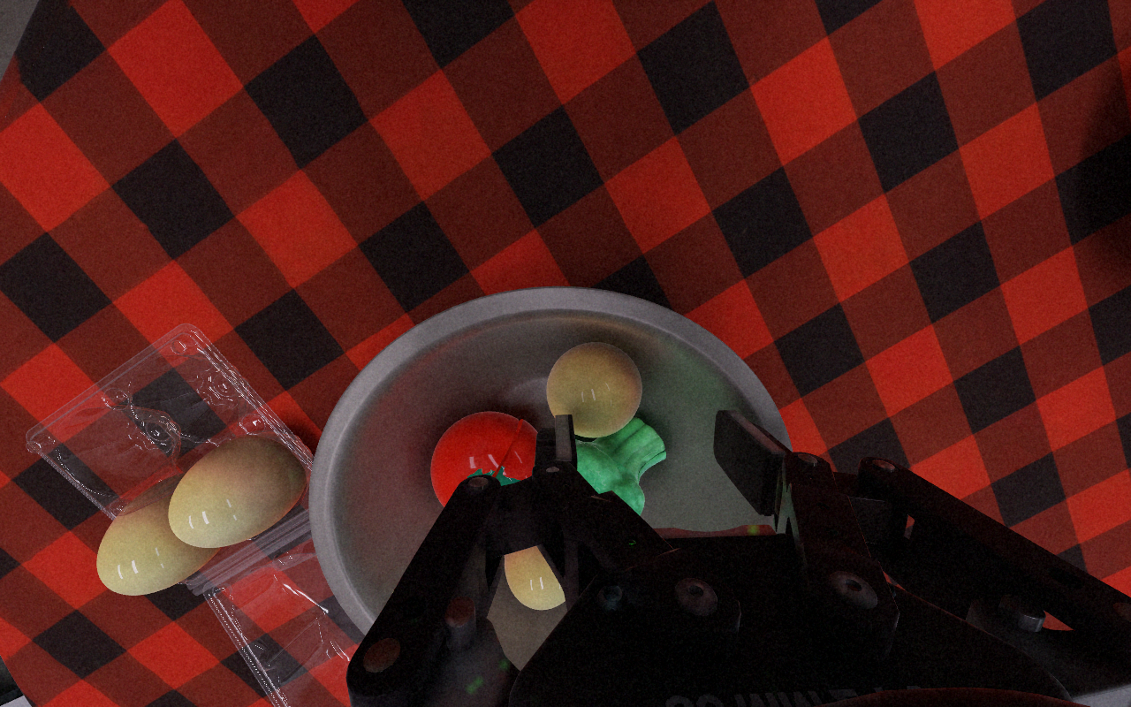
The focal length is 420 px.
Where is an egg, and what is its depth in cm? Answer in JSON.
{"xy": [210, 505], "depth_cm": 17.3}
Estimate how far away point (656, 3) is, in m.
0.19
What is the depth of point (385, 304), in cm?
21.7
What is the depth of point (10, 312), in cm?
21.0
